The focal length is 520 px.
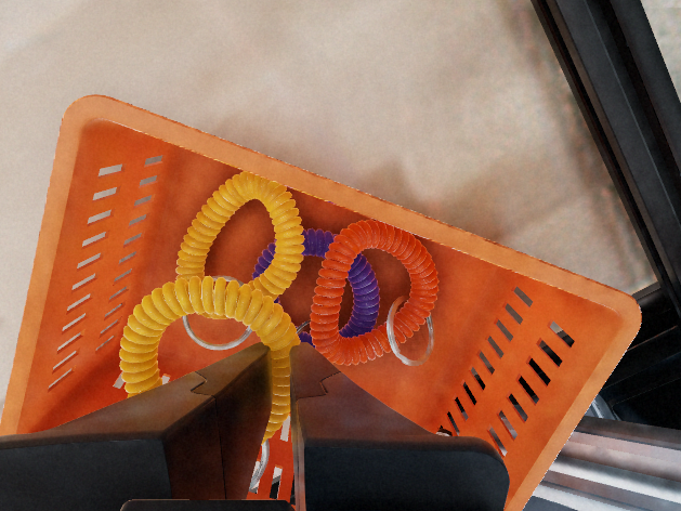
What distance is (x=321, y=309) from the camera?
0.170 m

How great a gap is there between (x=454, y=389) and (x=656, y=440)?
0.223 ft

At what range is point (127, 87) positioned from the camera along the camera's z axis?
17.1cm

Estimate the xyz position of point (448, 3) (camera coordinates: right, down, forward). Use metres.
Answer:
(0.034, -0.079, 0.163)

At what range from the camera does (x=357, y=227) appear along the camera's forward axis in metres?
0.171

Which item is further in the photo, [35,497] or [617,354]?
[617,354]

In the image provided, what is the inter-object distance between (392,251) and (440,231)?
0.049 metres

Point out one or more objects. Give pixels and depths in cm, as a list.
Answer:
- yellow spiral plastic bracelet (157, 315): 13.1 cm
- red spiral plastic bracelet (408, 251): 17.7 cm

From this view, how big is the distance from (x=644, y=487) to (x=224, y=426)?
4.93 inches

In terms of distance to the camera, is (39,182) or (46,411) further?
(39,182)

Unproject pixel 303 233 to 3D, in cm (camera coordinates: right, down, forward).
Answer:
(-1.3, -0.8, 17.7)

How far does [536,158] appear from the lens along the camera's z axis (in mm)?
180

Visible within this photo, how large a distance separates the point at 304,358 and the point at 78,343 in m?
0.086

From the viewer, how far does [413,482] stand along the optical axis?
72 millimetres

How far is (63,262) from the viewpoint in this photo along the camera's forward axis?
134mm

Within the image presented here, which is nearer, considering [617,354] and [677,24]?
[617,354]

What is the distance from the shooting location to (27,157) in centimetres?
17.8

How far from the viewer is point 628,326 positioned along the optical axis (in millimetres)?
137
